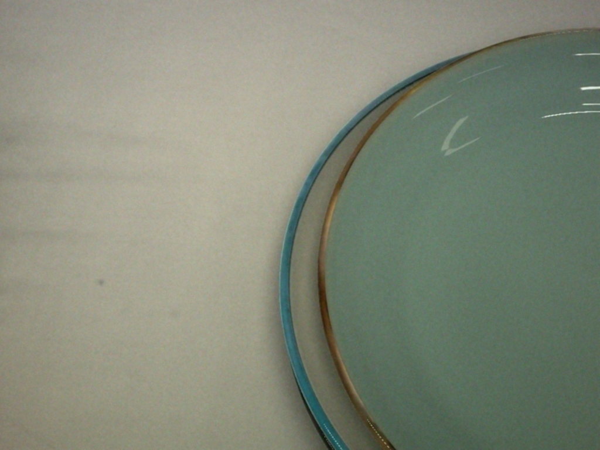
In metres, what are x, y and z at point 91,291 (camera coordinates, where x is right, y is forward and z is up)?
(-0.074, 0.414, -0.024)

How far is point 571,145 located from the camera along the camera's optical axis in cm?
41.4

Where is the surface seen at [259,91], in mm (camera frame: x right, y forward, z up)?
(-16, 462, 53)

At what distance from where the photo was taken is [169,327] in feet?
1.330

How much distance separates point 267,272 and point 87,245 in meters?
0.067

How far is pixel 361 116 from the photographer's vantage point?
41.6cm

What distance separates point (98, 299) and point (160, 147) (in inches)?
2.72

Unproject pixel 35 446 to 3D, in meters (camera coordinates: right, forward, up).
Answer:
(-0.087, 0.382, -0.073)

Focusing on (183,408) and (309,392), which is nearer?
(309,392)

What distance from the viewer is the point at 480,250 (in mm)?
392

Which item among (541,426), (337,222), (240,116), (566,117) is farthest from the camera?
(240,116)

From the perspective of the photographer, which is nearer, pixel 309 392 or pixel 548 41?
pixel 309 392

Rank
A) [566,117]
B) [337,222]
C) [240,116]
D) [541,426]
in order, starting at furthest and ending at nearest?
1. [240,116]
2. [566,117]
3. [337,222]
4. [541,426]

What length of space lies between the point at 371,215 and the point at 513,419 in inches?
3.27

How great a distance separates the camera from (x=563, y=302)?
0.380 metres

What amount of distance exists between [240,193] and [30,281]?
8.3 centimetres

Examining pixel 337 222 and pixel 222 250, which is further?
pixel 222 250

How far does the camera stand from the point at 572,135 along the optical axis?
416mm

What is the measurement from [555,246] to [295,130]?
0.115 m

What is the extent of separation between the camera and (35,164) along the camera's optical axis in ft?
1.460

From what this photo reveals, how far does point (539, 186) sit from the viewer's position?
40.5 centimetres

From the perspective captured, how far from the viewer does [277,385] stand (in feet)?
1.288

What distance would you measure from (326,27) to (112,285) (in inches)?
5.71
